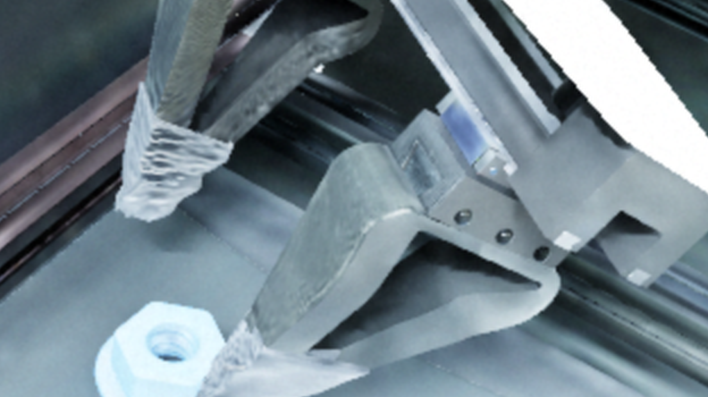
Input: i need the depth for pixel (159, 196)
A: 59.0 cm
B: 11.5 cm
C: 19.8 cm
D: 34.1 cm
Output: D
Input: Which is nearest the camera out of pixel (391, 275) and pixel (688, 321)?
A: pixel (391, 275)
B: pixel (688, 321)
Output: A
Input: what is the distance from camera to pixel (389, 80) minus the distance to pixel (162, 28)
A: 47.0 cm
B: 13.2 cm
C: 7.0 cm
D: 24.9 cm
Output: B
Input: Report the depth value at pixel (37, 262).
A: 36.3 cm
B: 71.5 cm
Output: A
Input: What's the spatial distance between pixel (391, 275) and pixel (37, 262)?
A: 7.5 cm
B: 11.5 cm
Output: B
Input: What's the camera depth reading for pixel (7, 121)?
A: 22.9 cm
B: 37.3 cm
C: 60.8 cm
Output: B
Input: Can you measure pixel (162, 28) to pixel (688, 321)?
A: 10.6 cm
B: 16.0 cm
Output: B
